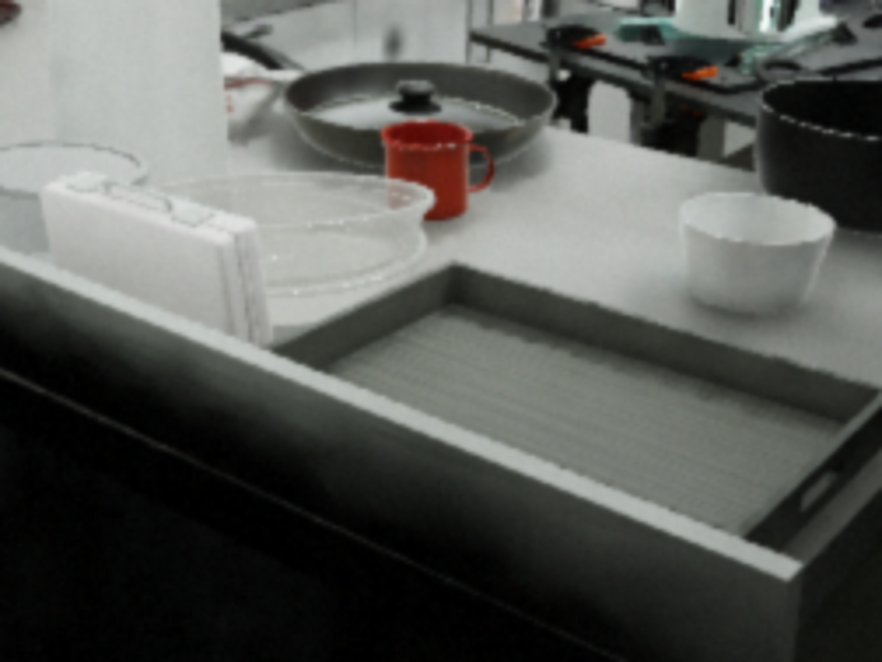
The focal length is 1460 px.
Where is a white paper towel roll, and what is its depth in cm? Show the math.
Pixel: (155, 33)
Opposite edges: (49, 55), (219, 44)
Apparent span = sqrt((219 - 49)^2 + (55 - 44)^2) = 170 px
Physical span ≈ 15.0 cm
Depth = focal length * physical span / apparent span = 1460 * 15.0 / 170 = 128.8 cm
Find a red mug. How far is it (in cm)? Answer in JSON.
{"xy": [435, 152], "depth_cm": 138.3}
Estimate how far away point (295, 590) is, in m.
1.23
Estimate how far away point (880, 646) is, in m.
1.07
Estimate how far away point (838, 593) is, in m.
0.95
